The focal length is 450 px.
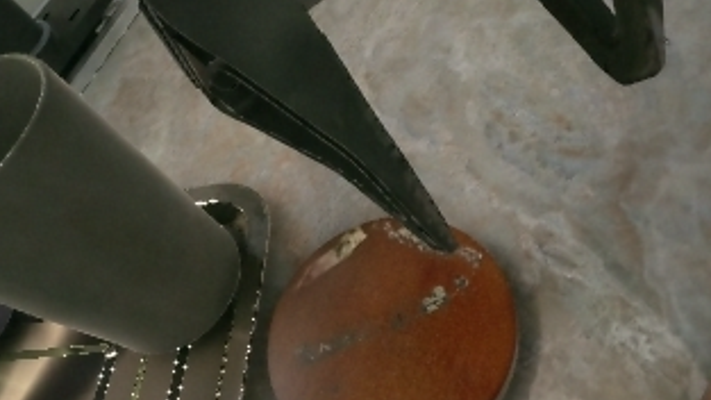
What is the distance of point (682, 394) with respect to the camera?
142 mm

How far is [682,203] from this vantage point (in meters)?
0.183

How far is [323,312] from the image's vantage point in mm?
199

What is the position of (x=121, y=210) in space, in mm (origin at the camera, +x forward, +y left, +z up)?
(176, 83, -7)

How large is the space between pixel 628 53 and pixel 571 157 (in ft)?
0.320

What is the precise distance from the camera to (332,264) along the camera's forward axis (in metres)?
0.213

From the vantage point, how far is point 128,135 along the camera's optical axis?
1.163 feet

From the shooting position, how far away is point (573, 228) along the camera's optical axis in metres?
0.193

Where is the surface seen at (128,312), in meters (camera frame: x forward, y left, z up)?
(0.192, 0.091, -0.049)

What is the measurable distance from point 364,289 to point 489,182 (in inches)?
3.25

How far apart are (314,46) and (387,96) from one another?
202 millimetres

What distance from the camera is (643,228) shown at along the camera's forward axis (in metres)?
0.182

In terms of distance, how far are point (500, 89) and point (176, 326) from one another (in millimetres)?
206

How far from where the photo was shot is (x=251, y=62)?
0.277 feet

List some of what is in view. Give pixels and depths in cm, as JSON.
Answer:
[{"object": "reddish brown round coaster", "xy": [396, 394], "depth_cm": 16.6}]
